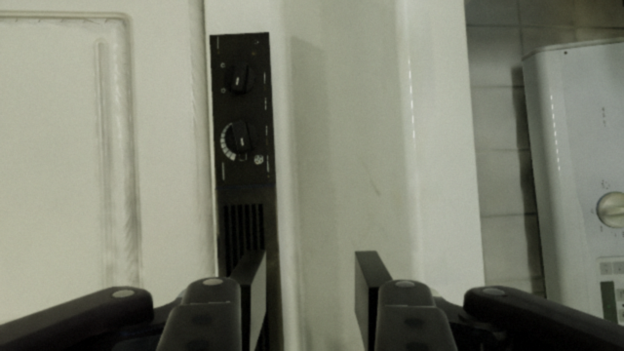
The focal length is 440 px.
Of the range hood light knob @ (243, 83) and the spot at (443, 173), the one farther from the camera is the range hood light knob @ (243, 83).
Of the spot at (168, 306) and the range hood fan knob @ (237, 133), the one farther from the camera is the range hood fan knob @ (237, 133).
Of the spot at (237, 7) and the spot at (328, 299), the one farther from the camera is the spot at (237, 7).
